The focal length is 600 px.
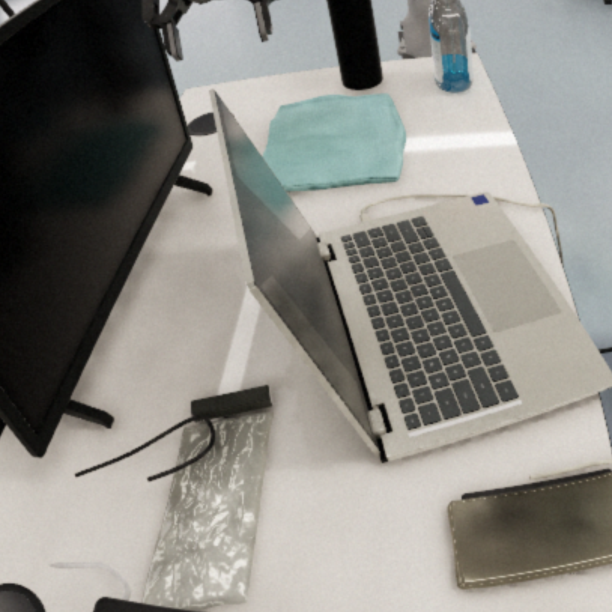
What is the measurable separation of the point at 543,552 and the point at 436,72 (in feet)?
2.603

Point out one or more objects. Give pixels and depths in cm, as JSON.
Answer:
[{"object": "teal towel", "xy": [352, 149], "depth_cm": 85.1}, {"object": "open silver laptop", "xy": [387, 315], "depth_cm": 60.3}, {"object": "flat rectangular case", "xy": [575, 537], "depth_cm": 40.7}, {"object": "black monitor", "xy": [36, 245], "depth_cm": 50.5}]

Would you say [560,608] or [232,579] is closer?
[560,608]

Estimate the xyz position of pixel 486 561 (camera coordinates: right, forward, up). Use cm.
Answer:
(13.9, 40.9, -19.1)

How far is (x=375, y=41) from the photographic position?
968mm

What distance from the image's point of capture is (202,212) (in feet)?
2.698

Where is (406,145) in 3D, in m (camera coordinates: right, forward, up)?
(0.153, 0.860, 0.236)

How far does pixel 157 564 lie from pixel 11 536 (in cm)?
15.9

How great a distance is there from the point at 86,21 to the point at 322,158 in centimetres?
39.0

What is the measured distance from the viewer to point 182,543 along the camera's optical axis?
0.459 metres

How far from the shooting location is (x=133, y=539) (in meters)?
0.478

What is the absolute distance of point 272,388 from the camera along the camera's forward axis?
57.9 centimetres

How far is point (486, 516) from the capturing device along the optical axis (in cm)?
43.6

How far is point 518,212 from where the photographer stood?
0.706 m

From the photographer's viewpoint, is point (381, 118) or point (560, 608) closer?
point (560, 608)

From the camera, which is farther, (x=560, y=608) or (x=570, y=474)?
(x=570, y=474)

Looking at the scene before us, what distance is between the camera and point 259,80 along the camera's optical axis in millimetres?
1137

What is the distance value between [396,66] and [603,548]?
0.933 m
